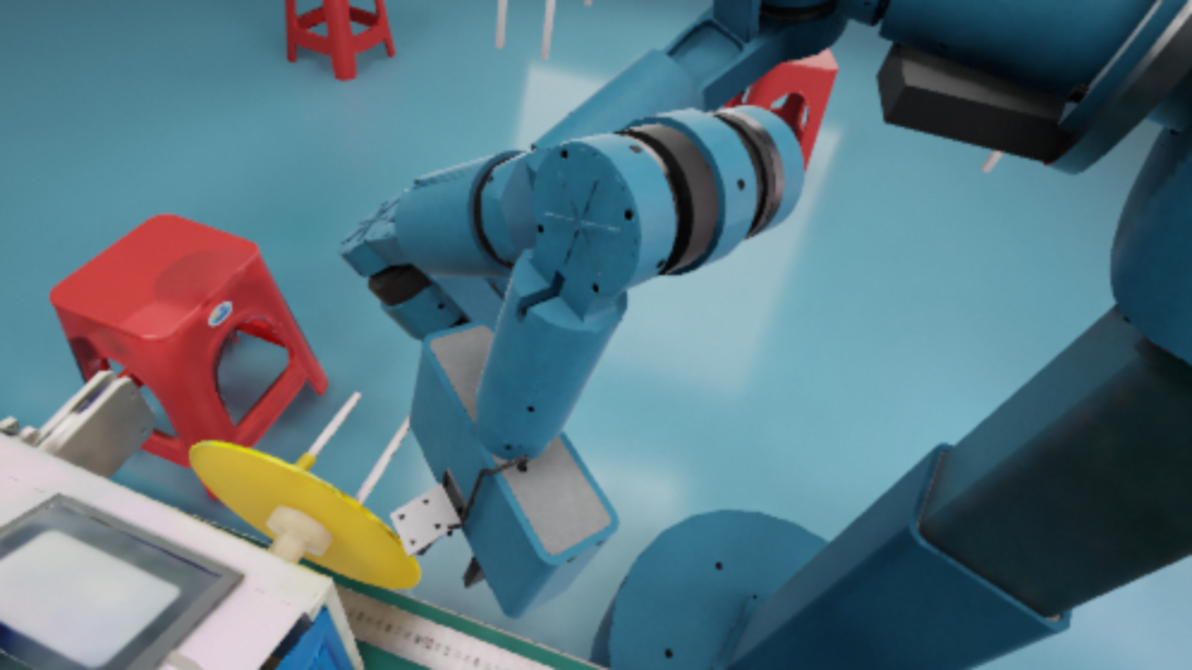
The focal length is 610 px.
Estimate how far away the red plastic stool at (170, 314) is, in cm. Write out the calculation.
Real size ~ 50.3 cm
Edge pixels: (117, 240), (258, 437)
Size in pixels = sqrt((258 - 117)**2 + (437 - 240)**2) = 242 px
Depth = focal length * real size / size in pixels = 610 * 50.3 / 242 = 126.8 cm
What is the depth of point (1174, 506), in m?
0.426
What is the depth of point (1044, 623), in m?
0.535
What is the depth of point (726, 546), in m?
1.133
